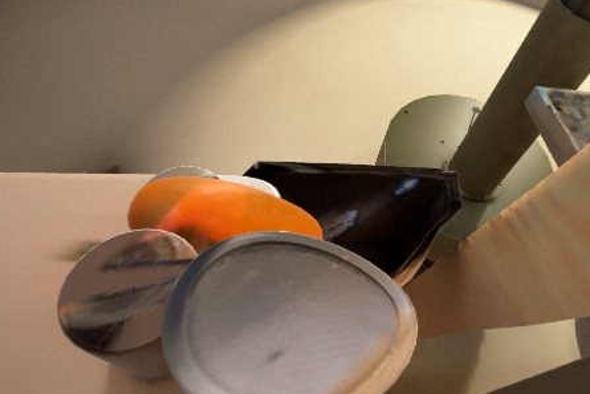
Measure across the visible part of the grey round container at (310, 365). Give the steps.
Actual size ≈ 12.5 cm
Edge pixels: (171, 289), (396, 379)
Size in the image = √((396 − 171)² + (379 − 289)²) = 242 px
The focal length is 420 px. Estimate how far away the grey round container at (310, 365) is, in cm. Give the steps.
Depth = focal length × actual size / size in the image = 420 × 12.5 / 242 = 21.7 cm
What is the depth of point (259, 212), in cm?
42.2
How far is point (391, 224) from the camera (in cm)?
87.4
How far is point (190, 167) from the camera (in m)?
0.511
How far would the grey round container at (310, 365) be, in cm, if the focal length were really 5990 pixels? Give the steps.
Depth = focal length × actual size / size in the image = 5990 × 12.5 / 242 = 309.4 cm
